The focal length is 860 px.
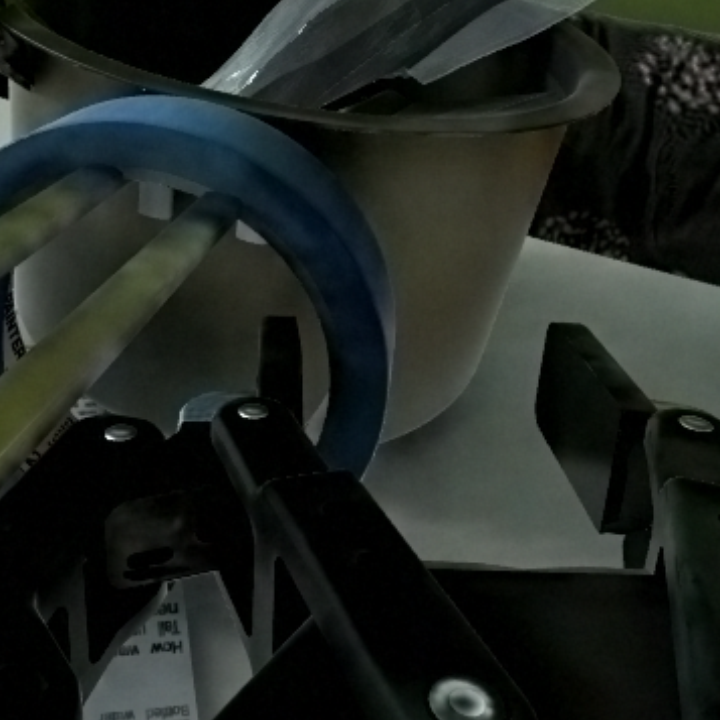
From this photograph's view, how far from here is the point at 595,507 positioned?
0.147 metres

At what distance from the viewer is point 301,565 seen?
0.090 m

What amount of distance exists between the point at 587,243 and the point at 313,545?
0.734m

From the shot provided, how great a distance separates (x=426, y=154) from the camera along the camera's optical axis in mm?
183

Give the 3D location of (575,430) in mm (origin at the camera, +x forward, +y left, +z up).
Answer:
(156, -36, -11)

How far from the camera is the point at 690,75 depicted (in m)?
0.729

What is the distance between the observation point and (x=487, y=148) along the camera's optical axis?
191 mm

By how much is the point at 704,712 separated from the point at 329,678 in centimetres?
3.1

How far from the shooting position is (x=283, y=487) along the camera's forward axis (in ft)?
0.325

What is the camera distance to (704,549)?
3.77 inches

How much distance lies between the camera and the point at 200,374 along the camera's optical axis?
211 mm

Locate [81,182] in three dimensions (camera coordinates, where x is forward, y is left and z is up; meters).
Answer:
(0.132, 0.045, 0.029)
